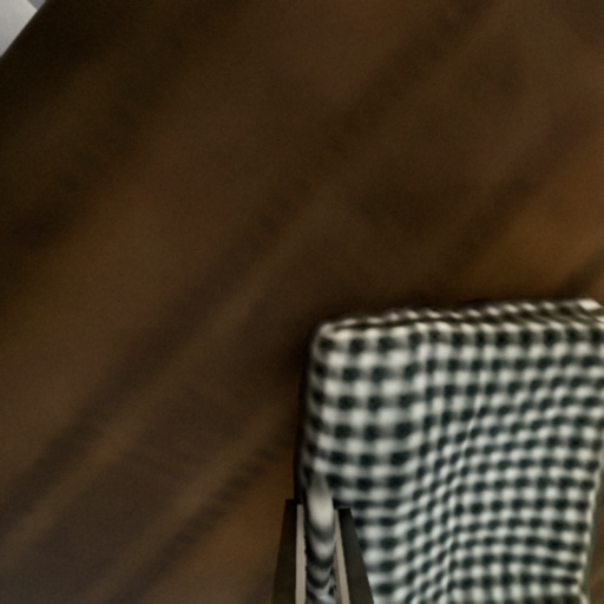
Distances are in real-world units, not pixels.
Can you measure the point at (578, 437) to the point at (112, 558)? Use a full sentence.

The Euclidean distance from the point at (578, 437) to the point at (112, 558) measures 20.8 cm.

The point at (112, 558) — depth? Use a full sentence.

The range from the camera to the point at (112, 558) is 11.5 cm.

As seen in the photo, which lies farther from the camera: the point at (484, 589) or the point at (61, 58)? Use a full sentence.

In terms of distance to the camera, between the point at (484, 589) and the point at (61, 58) the larger belongs to the point at (484, 589).

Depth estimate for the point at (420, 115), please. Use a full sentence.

The point at (420, 115) is at a depth of 9.5 cm.

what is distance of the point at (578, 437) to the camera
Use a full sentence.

The point at (578, 437) lies at roughly 10.7 cm from the camera.

